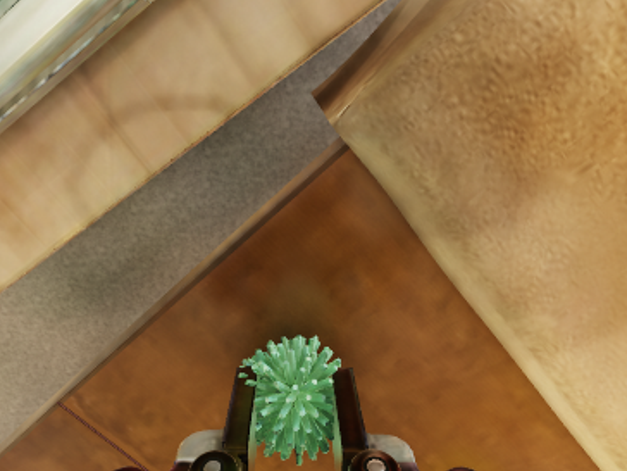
Input: Is the distance from the camera to the green spiky ball at (298, 408) greater than the distance to point (135, 142)?
Output: No.
Input: How much distance separates the camera from point (452, 125), in mm? Digits only.
Output: 136
Input: How far off is point (550, 254) from whoever took this picture, in mm? Digits only.
Output: 151
Input: Checking: how far is point (383, 423) from my camera right now, in mm? Digits only.
Output: 184
